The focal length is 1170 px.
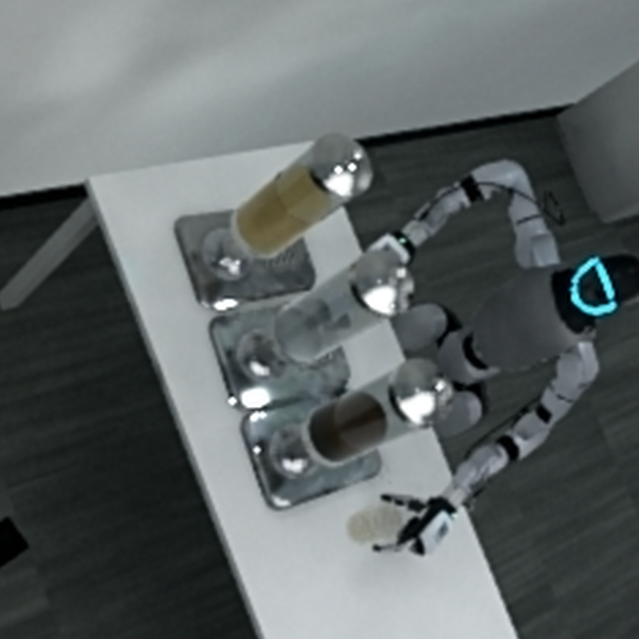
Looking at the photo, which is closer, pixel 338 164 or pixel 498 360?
pixel 338 164

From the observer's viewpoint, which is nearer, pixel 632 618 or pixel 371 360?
pixel 371 360

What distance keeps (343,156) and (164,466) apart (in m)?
1.28

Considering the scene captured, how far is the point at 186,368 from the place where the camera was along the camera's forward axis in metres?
2.46

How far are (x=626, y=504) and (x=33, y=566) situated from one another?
204.4 cm

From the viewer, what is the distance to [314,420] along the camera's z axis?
232.5 cm

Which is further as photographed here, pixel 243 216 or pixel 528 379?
pixel 528 379

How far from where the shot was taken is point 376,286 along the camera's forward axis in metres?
2.12

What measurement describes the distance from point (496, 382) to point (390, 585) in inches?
55.64

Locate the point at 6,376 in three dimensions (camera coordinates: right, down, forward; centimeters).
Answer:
(-76.9, 14.2, 301.5)

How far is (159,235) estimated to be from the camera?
253.3 centimetres

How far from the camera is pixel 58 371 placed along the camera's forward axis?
308.7cm

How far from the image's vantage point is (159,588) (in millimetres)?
3035

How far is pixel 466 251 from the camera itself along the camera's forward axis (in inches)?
155.77

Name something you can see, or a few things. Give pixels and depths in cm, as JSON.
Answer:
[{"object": "drink dispenser", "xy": [297, 327], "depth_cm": 229.6}]

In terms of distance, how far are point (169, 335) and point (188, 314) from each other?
69 mm

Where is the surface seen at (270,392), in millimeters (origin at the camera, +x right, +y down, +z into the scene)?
(-102, 156, 2520)

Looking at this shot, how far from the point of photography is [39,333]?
10.152 feet
